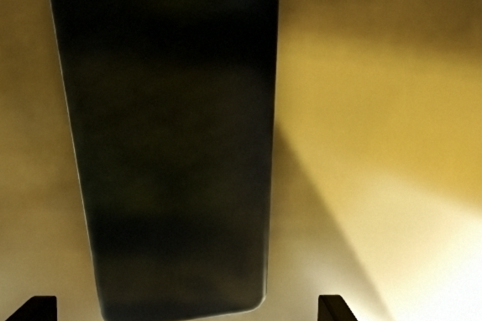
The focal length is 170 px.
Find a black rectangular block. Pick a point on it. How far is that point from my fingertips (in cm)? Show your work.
Where the fingertips would meet: at (195, 284), depth ≈ 7.0 cm
Black rectangular block: at (184, 94), depth ≈ 4.8 cm
Ahead = object depth - fingertip depth = 4.8 - 7.0 = -2.2 cm
Right of the fingertips ≈ 0.1 cm
Down from the fingertips ≈ -7.2 cm
Straight-line distance = sqrt(ahead^2 + right^2 + down^2) = sqrt((-2.2)^2 + 0.1^2 + (-7.2)^2) = 7.5 cm
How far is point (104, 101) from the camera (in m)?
0.046
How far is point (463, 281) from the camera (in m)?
0.108
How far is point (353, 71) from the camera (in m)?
0.073
